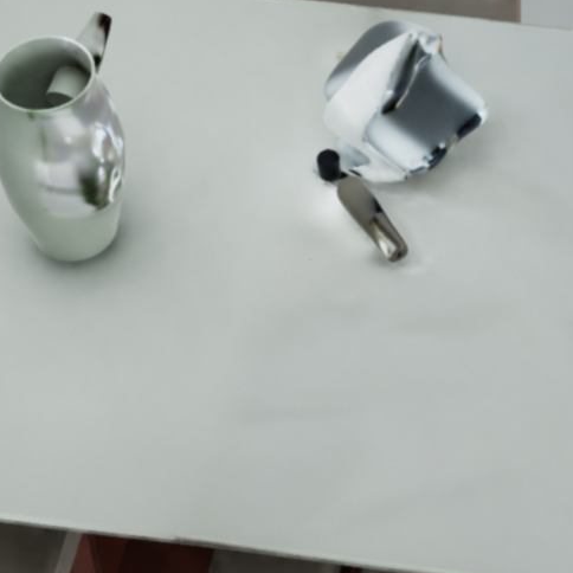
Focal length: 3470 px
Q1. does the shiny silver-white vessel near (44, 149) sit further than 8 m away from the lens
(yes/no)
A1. no

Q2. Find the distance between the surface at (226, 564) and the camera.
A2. about 4.50 m

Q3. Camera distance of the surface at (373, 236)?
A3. about 4.41 m

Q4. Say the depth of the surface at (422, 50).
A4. about 4.39 m

